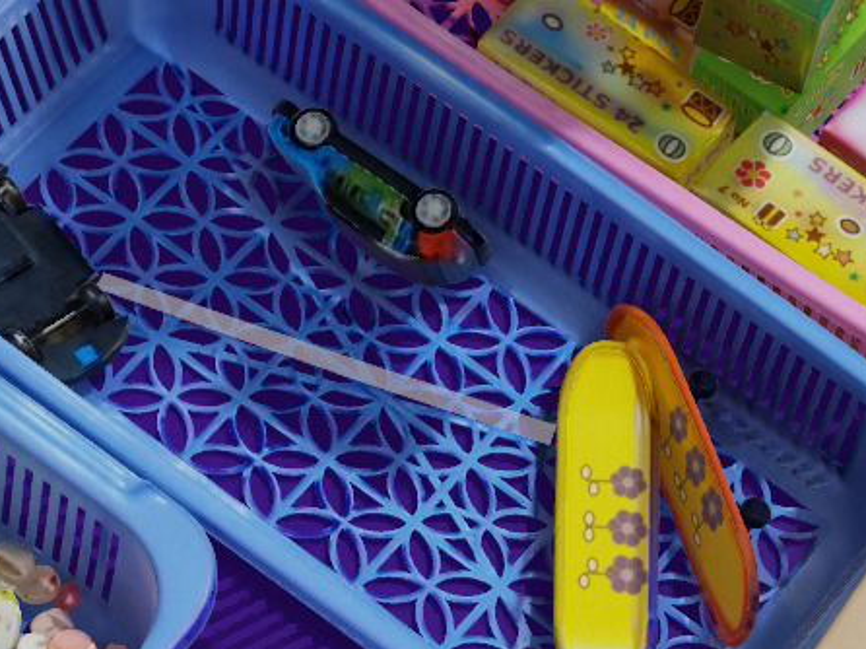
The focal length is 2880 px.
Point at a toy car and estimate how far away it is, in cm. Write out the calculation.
Position in the image: (381, 212)
Edges: (268, 129), (475, 269)
Size in the image = √((475 − 268)² + (269 − 129)²) = 250 px
Actual size ≈ 6.3 cm
Depth = focal length × actual size / size in the image = 2880 × 6.3 / 250 = 72.6 cm
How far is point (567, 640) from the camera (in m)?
0.691
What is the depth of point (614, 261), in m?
0.728
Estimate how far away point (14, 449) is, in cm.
66.5
